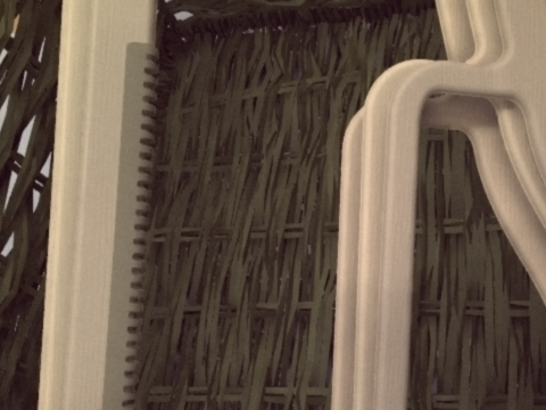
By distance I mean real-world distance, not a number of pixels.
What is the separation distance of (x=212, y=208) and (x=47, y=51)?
76 mm

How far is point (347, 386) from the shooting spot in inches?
5.99

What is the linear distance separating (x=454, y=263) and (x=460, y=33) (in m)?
0.090

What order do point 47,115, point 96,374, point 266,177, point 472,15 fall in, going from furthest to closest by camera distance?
1. point 266,177
2. point 47,115
3. point 472,15
4. point 96,374

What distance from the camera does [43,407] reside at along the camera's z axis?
0.141 meters

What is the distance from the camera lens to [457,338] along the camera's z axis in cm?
22.0

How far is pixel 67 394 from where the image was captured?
0.131 meters

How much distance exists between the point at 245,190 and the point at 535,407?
0.384 feet

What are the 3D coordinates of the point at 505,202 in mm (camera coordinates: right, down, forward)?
(47, -1, 157)

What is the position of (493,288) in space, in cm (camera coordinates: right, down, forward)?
(6.4, 2.4, 22.3)

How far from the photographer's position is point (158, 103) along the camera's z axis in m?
0.294

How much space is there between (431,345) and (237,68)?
0.128 meters

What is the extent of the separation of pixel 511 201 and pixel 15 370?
0.142m

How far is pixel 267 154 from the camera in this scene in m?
0.268

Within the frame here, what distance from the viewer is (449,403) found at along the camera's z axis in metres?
0.214

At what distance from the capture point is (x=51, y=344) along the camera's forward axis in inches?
5.49

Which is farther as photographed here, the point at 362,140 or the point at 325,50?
the point at 325,50

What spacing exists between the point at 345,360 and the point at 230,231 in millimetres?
117

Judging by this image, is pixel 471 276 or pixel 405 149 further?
pixel 471 276

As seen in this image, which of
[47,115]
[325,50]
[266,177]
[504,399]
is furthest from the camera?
[325,50]

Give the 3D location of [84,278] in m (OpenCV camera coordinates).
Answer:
(-0.032, 0.013, 0.133)

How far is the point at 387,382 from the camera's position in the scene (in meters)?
0.140

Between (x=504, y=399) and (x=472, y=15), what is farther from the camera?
(x=504, y=399)
